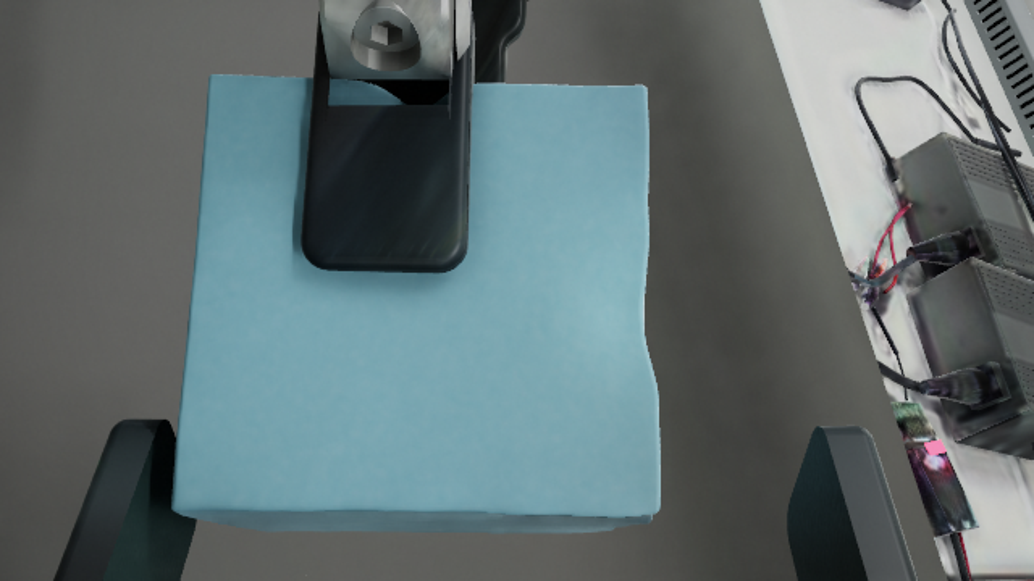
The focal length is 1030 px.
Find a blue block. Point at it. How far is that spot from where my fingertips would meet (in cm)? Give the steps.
Where the fingertips would meet: pixel (486, 391), depth ≈ 15.1 cm
Blue block: pixel (294, 344), depth ≈ 13.2 cm
Ahead = object depth − fingertip depth = 13.2 − 15.1 = -1.9 cm
Right of the fingertips ≈ -2.4 cm
Down from the fingertips ≈ -0.8 cm
Straight-line distance = √(ahead² + right² + down²) = √((-1.9)² + (-2.4)² + (-0.8)²) = 3.2 cm
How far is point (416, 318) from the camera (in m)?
0.133
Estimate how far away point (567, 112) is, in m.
0.141
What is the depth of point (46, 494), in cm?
34.7
